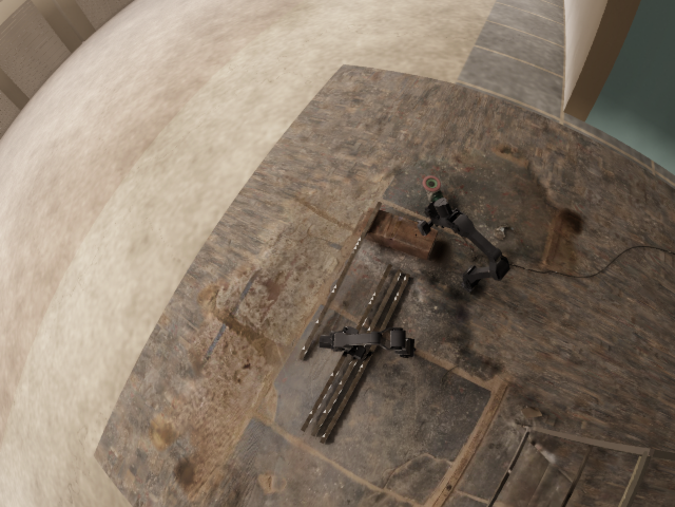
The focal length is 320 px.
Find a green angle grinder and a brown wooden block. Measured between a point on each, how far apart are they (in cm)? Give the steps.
Green angle grinder: at (436, 192), depth ≈ 171.2 cm
Brown wooden block: at (390, 227), depth ≈ 165.6 cm
Difference in the image plane ≈ 33.7 cm
Depth difference = 171.2 - 165.6 = 5.6 cm
Straight-line distance = √(difference in the image plane² + depth difference²) = √(33.7² + 5.6²) = 34.2 cm
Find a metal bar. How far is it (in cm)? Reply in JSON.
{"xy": [313, 410], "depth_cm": 141.1}
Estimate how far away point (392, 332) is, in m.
1.152
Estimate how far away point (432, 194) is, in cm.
171.4
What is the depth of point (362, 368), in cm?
147.8
